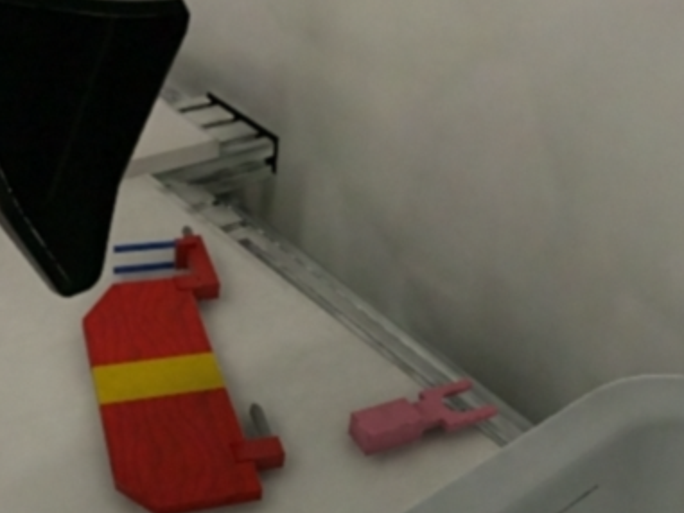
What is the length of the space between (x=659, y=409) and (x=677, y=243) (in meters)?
0.191

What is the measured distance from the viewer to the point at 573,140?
1.728 ft

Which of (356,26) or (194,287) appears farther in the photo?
(356,26)

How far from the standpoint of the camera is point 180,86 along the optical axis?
0.809m

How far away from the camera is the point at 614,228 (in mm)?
523

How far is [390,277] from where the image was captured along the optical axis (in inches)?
26.48

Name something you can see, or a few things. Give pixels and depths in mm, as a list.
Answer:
- clip (399, 417): 453 mm
- rudder (157, 382): 460 mm

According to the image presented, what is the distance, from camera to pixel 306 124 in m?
0.697

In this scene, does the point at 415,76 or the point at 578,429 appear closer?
the point at 578,429

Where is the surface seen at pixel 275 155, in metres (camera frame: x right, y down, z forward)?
(-0.047, -0.072, 0.732)

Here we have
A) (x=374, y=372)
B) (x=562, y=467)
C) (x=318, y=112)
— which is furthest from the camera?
(x=318, y=112)

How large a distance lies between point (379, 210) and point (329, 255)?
7.1 cm

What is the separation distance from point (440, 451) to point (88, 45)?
0.284 meters

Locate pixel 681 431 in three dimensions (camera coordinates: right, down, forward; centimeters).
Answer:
(10.6, 5.4, 32.6)

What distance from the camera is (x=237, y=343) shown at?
1.656 ft

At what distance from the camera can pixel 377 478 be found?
0.438m

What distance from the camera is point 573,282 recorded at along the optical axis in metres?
0.554

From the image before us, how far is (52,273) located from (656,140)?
0.327 meters
